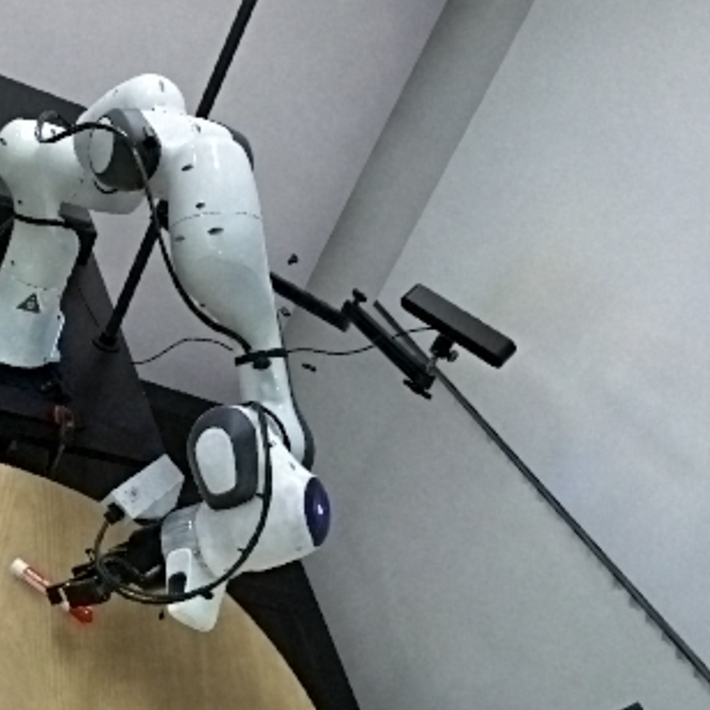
I'd like the distance from the camera to the surface at [386, 243]. [meters] Digits only. 2.82
Is the surface at [524, 480] nearer than 4.8 m to the camera or not? Reply YES or NO. YES
Give me the direct distance from the surface at [399, 291] to the surface at [450, 146]. [meters] Digits only. 0.46
What depth would a depth sensor at the camera report for the surface at [72, 307]? [meters] Digits only. 1.82
How far away does the surface at [399, 291] sit from the point where this was shot? [meters] Digits only. 2.62
Estimate depth: the surface at [450, 146]. [meters] Digits only. 2.65
